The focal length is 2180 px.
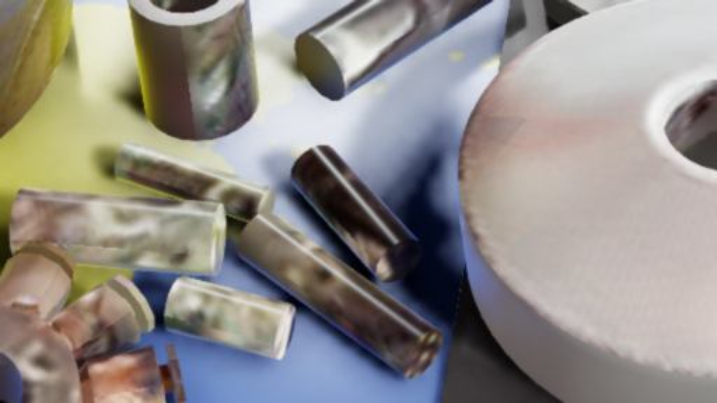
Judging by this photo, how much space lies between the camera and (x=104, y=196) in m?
0.47

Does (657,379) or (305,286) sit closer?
(657,379)

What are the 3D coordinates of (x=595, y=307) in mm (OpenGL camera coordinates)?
(46, -21, -422)

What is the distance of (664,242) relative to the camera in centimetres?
42.5

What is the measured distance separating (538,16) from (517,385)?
0.371 ft

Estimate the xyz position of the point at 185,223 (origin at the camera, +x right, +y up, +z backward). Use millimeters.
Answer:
(-37, -5, -462)

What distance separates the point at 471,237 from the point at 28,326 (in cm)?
9.1

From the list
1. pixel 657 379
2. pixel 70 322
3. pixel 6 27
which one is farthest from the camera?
pixel 6 27

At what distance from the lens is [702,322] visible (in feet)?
1.37

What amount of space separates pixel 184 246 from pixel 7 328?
43mm

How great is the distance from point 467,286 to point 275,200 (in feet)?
0.16

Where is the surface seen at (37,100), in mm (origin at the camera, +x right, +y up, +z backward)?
(-75, 24, -511)

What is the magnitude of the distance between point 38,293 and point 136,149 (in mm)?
50

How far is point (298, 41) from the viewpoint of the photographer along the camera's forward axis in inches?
19.84

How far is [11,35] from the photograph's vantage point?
0.48 meters

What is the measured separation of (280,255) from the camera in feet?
1.51

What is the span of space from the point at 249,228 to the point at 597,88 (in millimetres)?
80

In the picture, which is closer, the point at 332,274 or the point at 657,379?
the point at 657,379

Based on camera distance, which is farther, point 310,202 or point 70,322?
point 310,202

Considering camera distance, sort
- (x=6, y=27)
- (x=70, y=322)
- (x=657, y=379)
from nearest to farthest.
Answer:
(x=657, y=379) → (x=70, y=322) → (x=6, y=27)

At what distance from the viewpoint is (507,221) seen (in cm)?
43.9

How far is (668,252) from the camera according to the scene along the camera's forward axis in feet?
1.39

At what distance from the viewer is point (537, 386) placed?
445 millimetres
